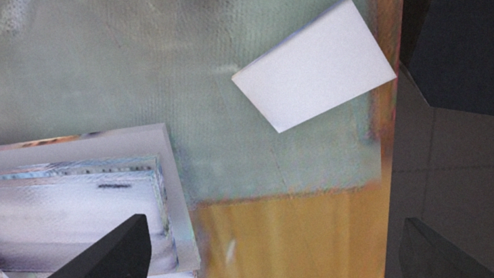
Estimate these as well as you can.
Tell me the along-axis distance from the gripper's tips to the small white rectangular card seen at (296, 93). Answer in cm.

4.9

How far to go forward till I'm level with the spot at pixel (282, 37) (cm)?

5.2

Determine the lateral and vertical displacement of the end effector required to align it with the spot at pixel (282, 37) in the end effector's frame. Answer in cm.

0.3 to the right and 3.8 up

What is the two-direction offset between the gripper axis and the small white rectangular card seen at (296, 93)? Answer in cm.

0.8 to the right and 1.9 up

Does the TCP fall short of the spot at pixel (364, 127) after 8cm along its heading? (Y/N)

N

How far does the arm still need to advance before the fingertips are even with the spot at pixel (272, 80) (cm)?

4.9

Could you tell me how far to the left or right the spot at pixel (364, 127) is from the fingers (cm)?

3.5 to the right

